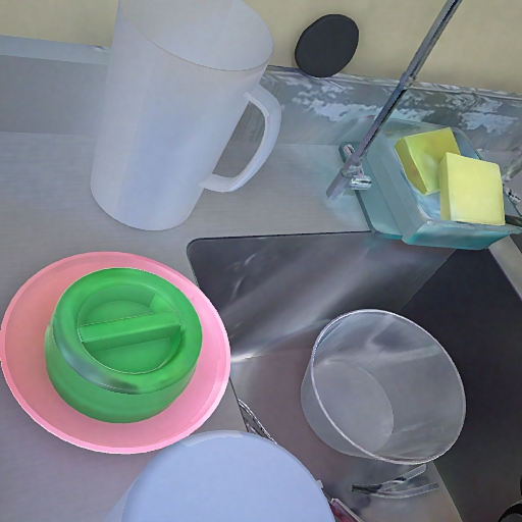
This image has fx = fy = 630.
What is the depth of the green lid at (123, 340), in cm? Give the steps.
Physical size ~ 13.2 cm
Edge pixels: (86, 415), (157, 275)
Size in the image = sqrt((157 - 86)**2 + (415 - 275)**2) = 157 px
Depth = focal length * physical size / size in the image = 630 * 13.2 / 157 = 53.0 cm
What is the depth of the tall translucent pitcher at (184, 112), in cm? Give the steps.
Physical size ~ 16.5 cm
Edge pixels: (103, 100), (279, 128)
Size in the image = sqrt((279 - 103)**2 + (128 - 100)**2) = 178 px
Depth = focal length * physical size / size in the image = 630 * 16.5 / 178 = 58.4 cm
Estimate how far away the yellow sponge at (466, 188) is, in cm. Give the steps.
Physical size ~ 8.3 cm
Edge pixels: (439, 188), (502, 188)
Size in the image = 502 - 439 = 63 px
Depth = focal length * physical size / size in the image = 630 * 8.3 / 63 = 83.0 cm
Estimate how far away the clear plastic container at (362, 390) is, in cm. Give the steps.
Physical size ~ 23.9 cm
Edge pixels: (306, 371), (465, 400)
Size in the image = sqrt((465 - 306)**2 + (400 - 371)**2) = 162 px
Depth = focal length * physical size / size in the image = 630 * 23.9 / 162 = 92.9 cm
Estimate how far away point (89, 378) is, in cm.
47.4
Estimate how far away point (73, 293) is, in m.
0.52
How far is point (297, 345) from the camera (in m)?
1.01
